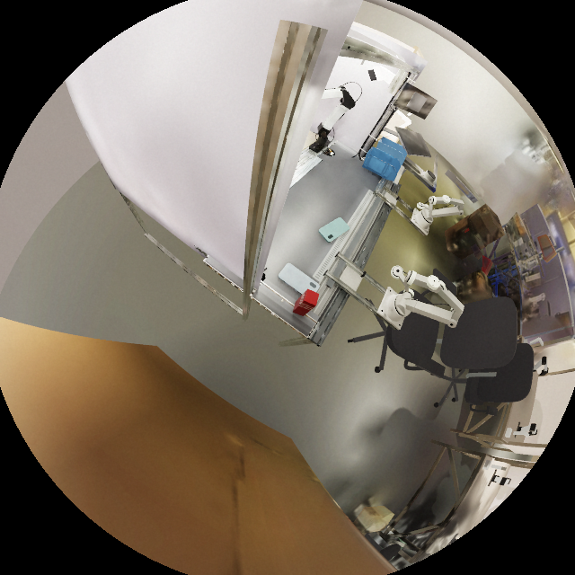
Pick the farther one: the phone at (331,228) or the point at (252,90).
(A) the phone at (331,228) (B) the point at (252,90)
(A)
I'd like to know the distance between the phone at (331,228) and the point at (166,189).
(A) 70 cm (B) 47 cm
(A)
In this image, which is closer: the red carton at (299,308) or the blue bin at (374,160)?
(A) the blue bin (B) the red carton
(B)
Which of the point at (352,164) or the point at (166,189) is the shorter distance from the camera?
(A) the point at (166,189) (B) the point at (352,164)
(A)
